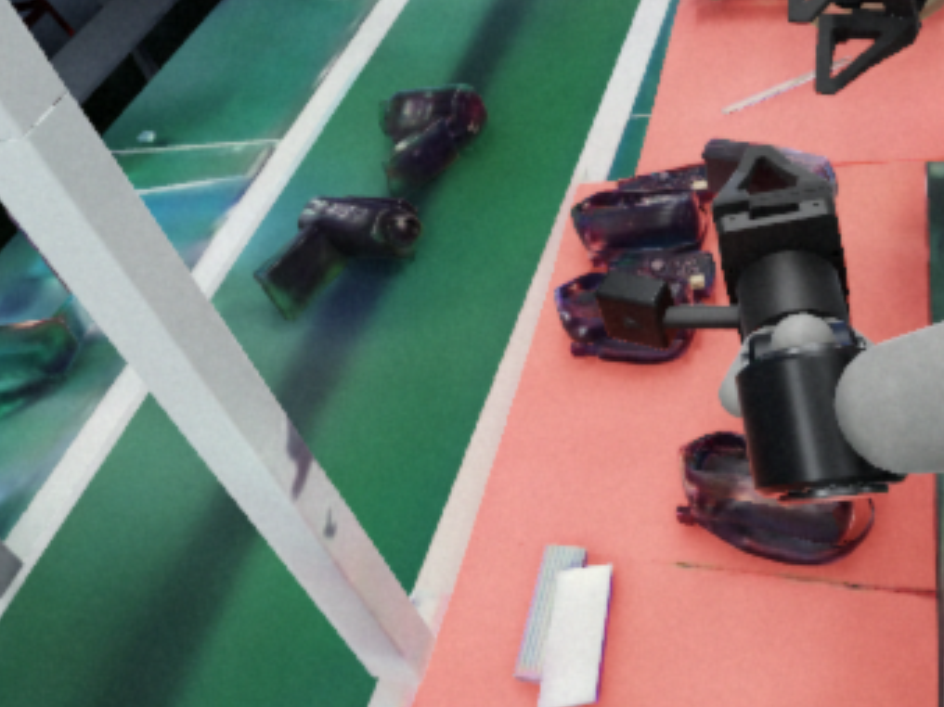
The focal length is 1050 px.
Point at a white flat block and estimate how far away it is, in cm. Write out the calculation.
Position in the image: (583, 686)
Opposite edges: (568, 706), (585, 565)
Size in pixels = sqrt((585 - 568)**2 + (706 - 565)**2) = 142 px
Physical size ~ 9.0 cm
Depth = focal length * physical size / size in pixels = 1050 * 9.0 / 142 = 66.5 cm
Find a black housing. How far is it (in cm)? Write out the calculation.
Position in the image: (616, 218)
Opposite edges: (573, 228), (706, 228)
Size in pixels = 706 - 573 = 133 px
Physical size ~ 11.1 cm
Depth = focal length * physical size / size in pixels = 1050 * 11.1 / 133 = 87.6 cm
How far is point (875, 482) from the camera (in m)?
0.429
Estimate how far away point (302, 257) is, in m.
1.018
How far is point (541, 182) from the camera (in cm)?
105.6
